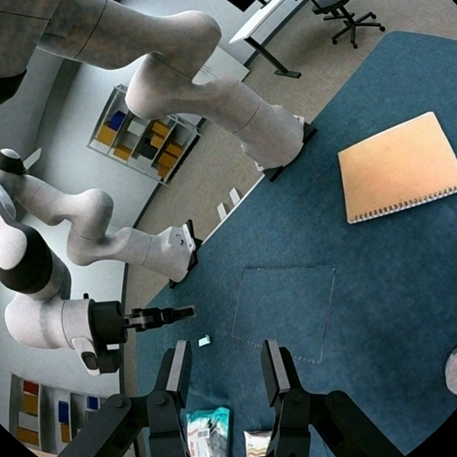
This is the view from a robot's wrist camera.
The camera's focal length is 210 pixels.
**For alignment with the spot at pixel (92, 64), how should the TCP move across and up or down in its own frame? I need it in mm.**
200mm to the left, then 269mm up.

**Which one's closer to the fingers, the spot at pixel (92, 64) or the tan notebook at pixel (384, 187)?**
The tan notebook at pixel (384, 187).

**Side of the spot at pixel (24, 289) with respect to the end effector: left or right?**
Left.

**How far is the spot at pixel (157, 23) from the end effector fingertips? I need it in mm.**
Approx. 412mm.

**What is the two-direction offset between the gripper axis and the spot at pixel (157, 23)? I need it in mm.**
104mm to the left, then 337mm up.

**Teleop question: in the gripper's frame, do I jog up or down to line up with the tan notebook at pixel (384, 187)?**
Up.

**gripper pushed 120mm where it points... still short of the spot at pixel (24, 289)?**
Nope.

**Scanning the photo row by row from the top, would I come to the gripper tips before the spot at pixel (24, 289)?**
Nope.

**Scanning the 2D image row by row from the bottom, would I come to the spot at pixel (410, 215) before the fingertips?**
Nope.

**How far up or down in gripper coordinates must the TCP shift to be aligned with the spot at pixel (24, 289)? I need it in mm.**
44mm down.

